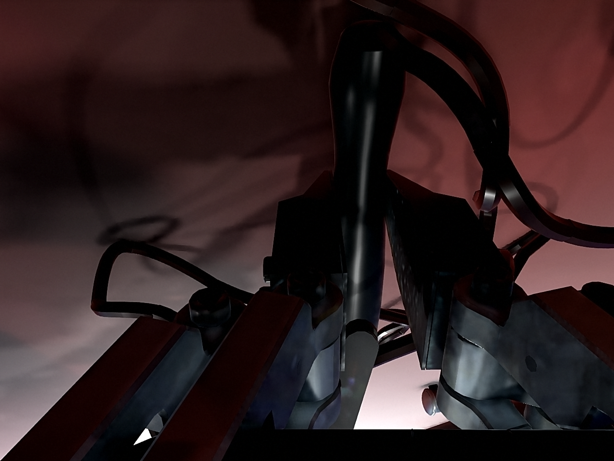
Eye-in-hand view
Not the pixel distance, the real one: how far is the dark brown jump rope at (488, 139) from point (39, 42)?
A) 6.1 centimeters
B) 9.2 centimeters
B
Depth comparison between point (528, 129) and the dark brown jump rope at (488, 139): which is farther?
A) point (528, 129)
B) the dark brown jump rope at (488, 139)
A
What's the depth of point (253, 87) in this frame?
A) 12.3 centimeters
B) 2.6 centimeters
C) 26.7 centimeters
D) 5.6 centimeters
A
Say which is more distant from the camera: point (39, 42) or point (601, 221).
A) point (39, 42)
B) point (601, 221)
B
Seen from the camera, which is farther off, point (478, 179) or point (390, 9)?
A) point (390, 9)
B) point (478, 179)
B
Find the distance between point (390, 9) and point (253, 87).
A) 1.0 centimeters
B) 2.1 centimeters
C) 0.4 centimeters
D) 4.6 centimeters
D
